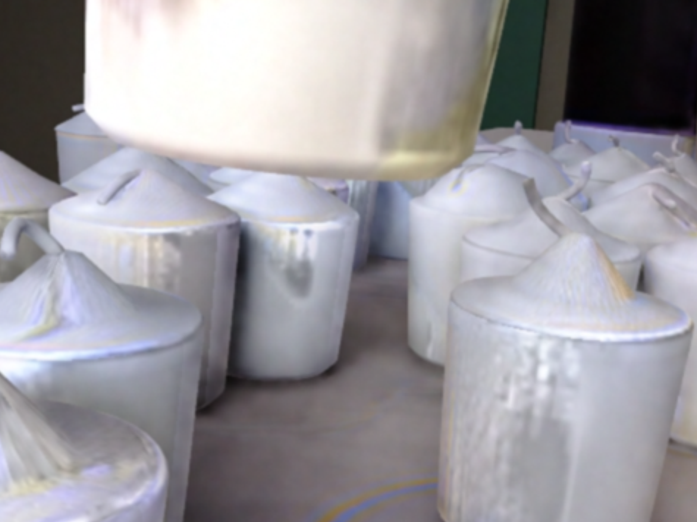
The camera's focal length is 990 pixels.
<question>distance from camera to the spot at (x=220, y=502)?</question>
<answer>Approximately 6.5 in.</answer>
<question>distance from camera to the spot at (x=593, y=285)?</question>
<answer>Approximately 5.8 in.</answer>
<question>distance from camera to the spot at (x=348, y=373)?</question>
<answer>Approximately 9.4 in.</answer>
<question>distance from camera to the spot at (x=235, y=304)?</question>
<answer>Approximately 8.7 in.</answer>
<question>distance from camera to the spot at (x=405, y=282)?</question>
<answer>Approximately 13.4 in.</answer>
<question>distance from camera to the spot at (x=643, y=88)?</question>
<answer>Approximately 17.7 in.</answer>
<question>I want to know how far the spot at (x=153, y=101) is from the camera.</question>
<answer>Approximately 2.9 in.</answer>
<question>Estimate, in the real 3D scene, the distance from the spot at (x=593, y=285) to the spot at (x=643, y=88).</question>
<answer>Approximately 12.9 in.</answer>
